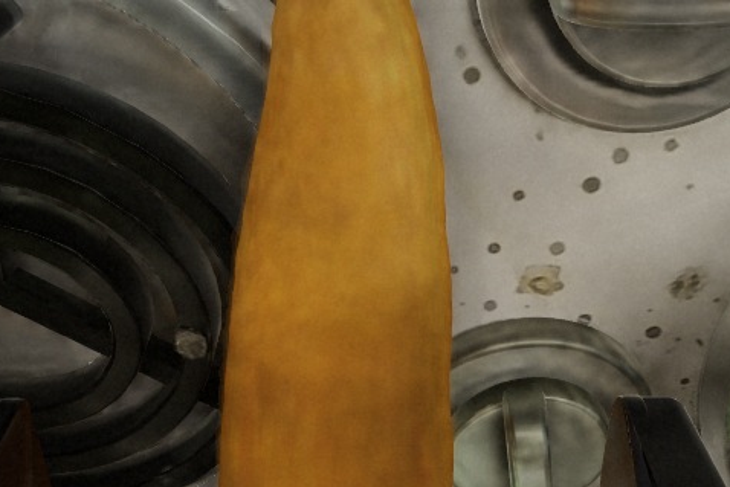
[request] Relative to the gripper's current aim, how far over and up or down is the surface at <49, 66> in cm?
[reply] That's 4.6 cm left and 2.8 cm up.
[request] the surface at <506, 480> less than 7 cm from the end effector fingertips
Yes or no?
[reply] No
[request] Please estimate how far the surface at <49, 66> lies ahead of the gripper tips along its pointing axis. Use cm.
[reply] I'd say 5.5 cm.
